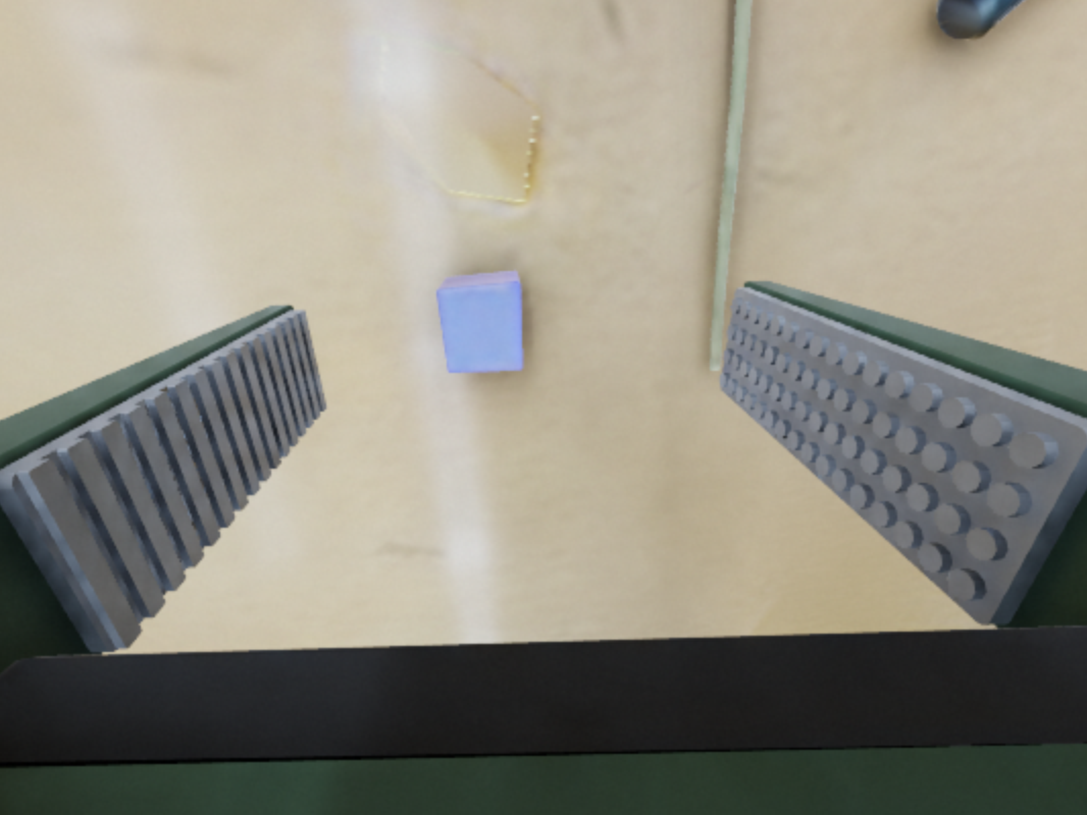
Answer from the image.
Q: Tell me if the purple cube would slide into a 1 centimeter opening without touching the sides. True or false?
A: false
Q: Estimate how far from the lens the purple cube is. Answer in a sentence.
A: I'd say 16.3 centimeters.
